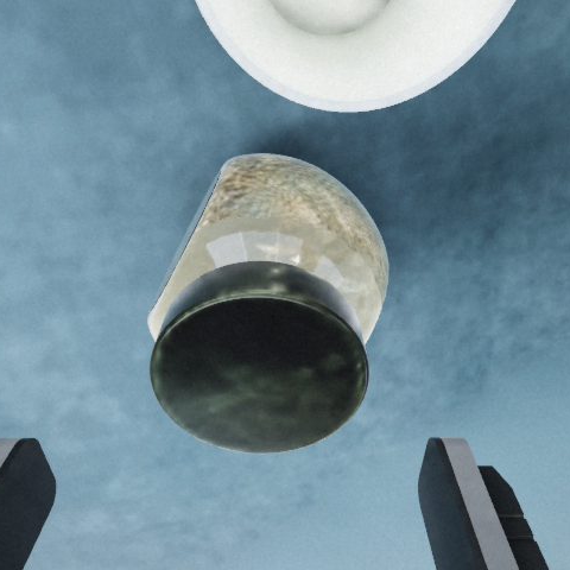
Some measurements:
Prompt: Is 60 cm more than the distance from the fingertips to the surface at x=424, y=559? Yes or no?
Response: Yes

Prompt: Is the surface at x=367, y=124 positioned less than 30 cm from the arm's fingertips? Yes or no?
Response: Yes

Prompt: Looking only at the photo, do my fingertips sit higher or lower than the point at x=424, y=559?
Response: Higher

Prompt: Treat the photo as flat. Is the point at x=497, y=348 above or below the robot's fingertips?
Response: Above

